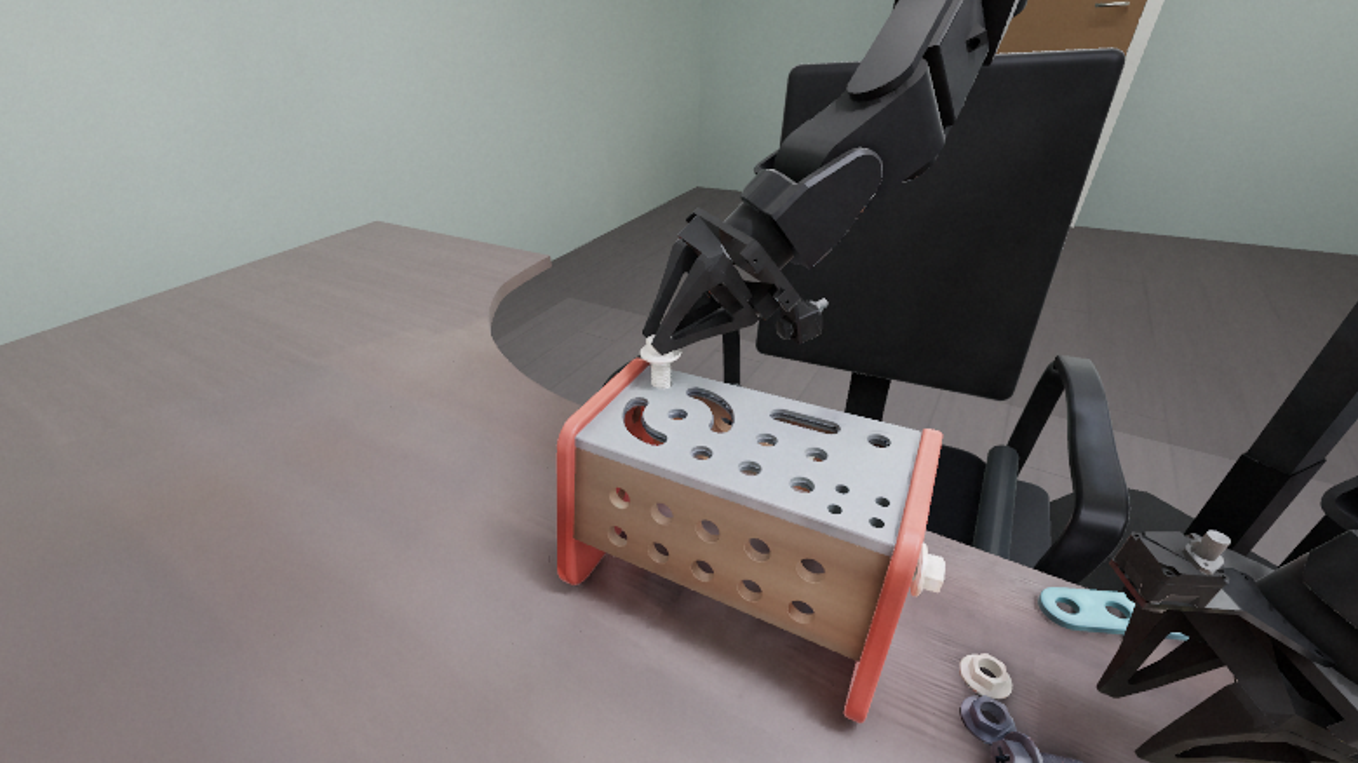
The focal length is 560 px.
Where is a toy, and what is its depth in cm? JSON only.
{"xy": [860, 593], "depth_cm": 34.0}
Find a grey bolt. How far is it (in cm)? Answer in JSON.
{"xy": [1021, 758], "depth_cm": 33.8}
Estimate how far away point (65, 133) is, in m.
1.47
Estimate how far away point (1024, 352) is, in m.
0.92
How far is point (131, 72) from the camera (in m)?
1.54
